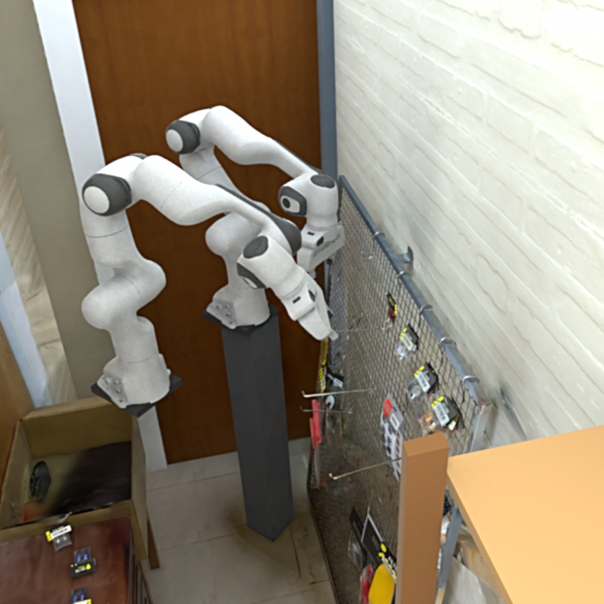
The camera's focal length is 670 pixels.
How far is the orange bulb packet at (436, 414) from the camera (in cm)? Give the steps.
Physical size ≈ 7.8 cm
Opposite edges: (421, 426), (451, 404)
Size in pixels = √((451 − 421)² + (426 − 404)²) = 37 px
Distance from the camera = focal length × physical size ÷ size in pixels = 670 × 7.8 ÷ 37 = 141.2 cm
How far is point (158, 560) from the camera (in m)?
2.630
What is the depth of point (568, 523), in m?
0.653
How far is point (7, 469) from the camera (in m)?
2.185
